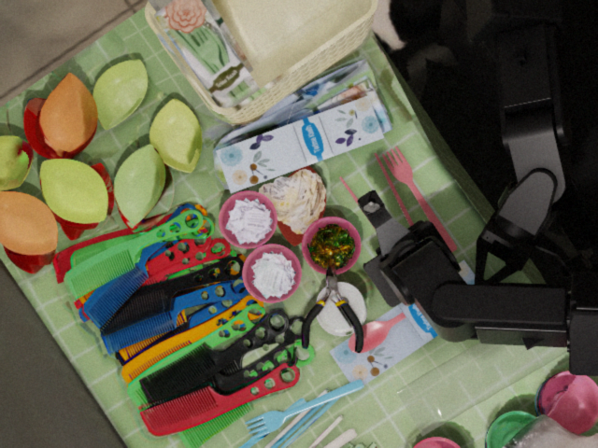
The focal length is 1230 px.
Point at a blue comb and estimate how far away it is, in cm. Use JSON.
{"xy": [116, 292], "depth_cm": 162.5}
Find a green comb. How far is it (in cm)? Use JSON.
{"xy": [198, 435], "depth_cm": 159.6}
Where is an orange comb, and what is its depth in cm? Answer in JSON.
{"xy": [146, 361], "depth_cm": 161.5}
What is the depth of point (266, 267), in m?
1.593
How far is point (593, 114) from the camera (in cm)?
177.7
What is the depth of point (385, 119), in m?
1.635
